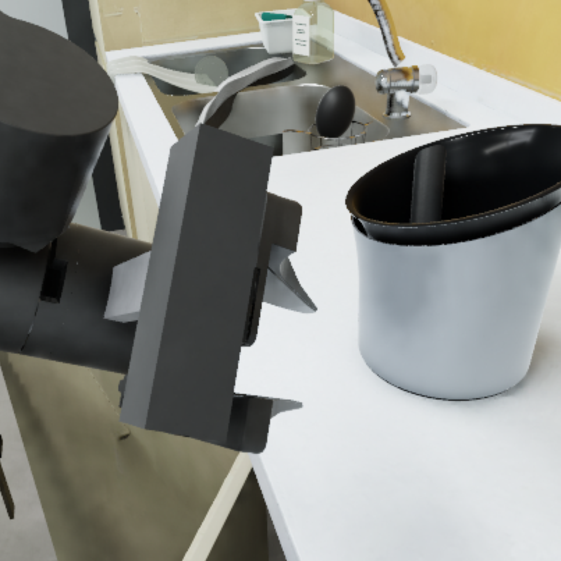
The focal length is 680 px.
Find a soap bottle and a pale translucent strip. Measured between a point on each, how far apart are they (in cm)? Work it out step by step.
Soap bottle: pixel (311, 50), depth ≈ 155.1 cm
Pale translucent strip: pixel (169, 77), depth ≈ 167.1 cm
Gap across the image ≈ 32.8 cm
Depth gap = 167.1 - 155.1 = 12.0 cm
Total distance = sqrt(gap across the image^2 + depth gap^2) = sqrt(32.8^2 + 12.0^2) = 34.9 cm
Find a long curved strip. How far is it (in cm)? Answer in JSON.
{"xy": [272, 73], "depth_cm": 152.8}
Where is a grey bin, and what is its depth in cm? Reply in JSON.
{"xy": [430, 344], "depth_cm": 53.0}
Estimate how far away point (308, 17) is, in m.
1.52
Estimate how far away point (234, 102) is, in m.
1.44
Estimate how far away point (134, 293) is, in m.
0.23
